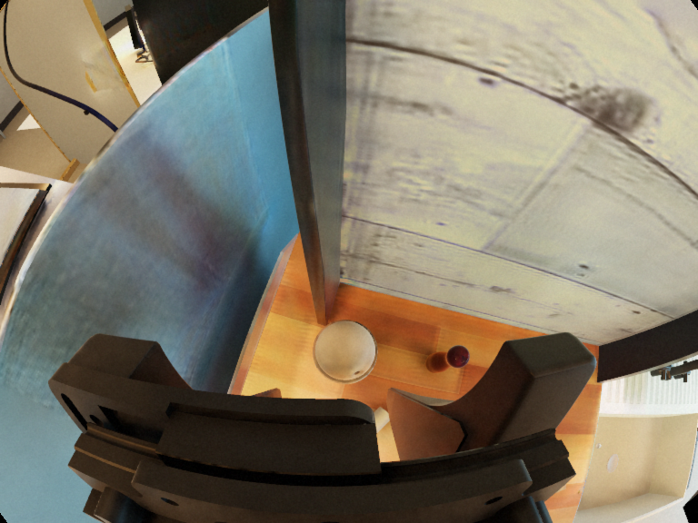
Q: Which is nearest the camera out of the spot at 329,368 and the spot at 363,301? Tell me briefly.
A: That's the spot at 329,368.
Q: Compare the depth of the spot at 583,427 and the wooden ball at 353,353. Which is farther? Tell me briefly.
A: The spot at 583,427, I'd say.
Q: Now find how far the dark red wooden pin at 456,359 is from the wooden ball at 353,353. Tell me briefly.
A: 7.4 cm
